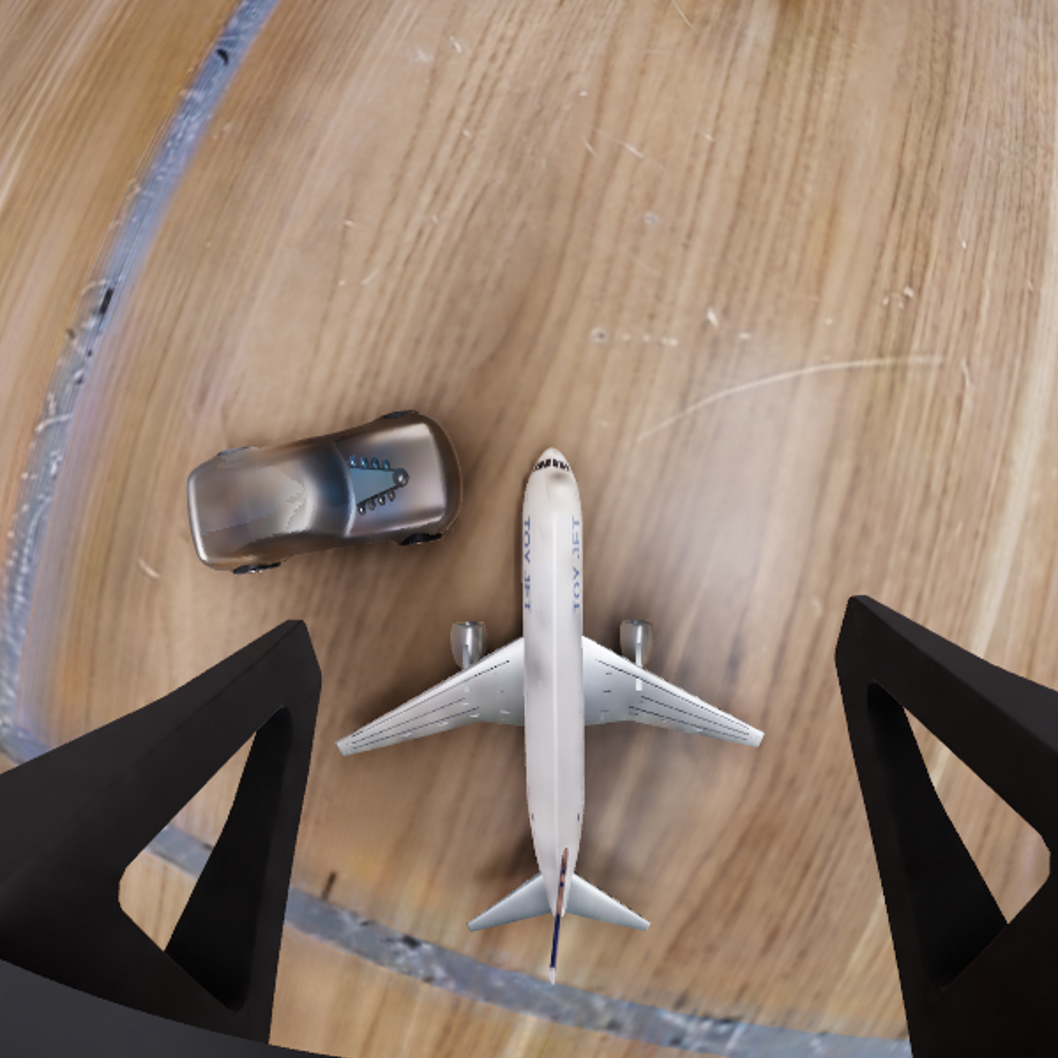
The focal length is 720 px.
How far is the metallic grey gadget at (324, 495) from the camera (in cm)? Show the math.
True span ≈ 3.5 cm
Edge pixels: (314, 436), (334, 549)
Span in pixels = √((334 − 314)² + (549 − 436)²) = 115 px
Distance = focal length × true span ÷ span in pixels = 720 × 3.5 ÷ 115 = 21.9 cm
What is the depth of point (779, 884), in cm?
21.4
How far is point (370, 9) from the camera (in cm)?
24.3
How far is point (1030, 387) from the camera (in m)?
0.233
